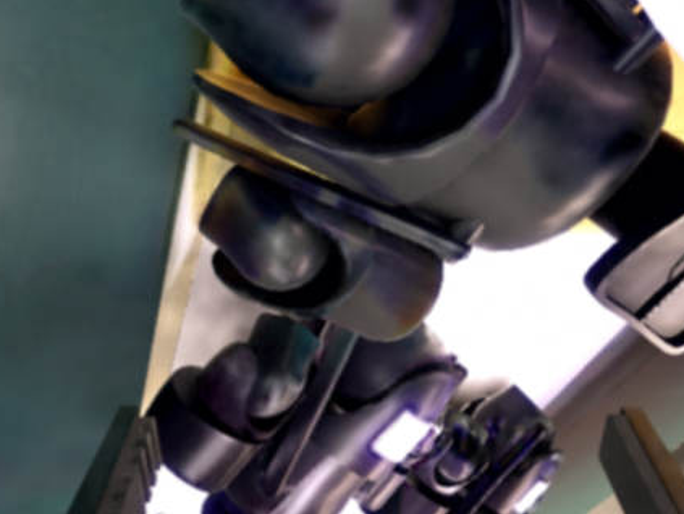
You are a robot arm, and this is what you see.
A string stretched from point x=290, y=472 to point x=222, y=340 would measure 10.4 centimeters.
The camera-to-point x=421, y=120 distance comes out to 23.0 centimeters.
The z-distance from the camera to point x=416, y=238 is 24.4 centimeters.
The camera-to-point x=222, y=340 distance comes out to 44.3 centimeters.
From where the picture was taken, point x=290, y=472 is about 37.9 centimeters away.
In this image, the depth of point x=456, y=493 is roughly 58.2 centimeters.
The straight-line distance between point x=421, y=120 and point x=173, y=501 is 50.6 centimeters.
